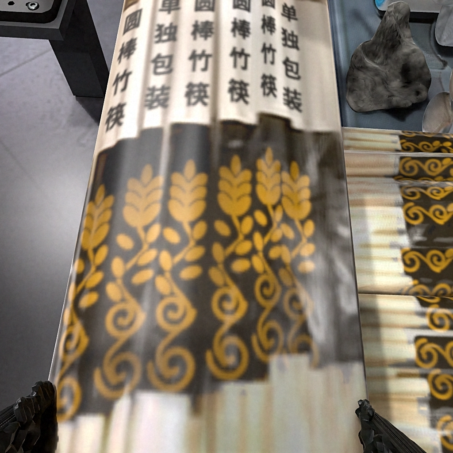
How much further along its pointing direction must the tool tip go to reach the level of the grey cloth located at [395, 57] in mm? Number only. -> 270
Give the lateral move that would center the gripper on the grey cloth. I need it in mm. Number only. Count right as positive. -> +134
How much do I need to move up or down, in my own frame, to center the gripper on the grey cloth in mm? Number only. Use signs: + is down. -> -100
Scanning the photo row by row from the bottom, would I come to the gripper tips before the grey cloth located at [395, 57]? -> yes
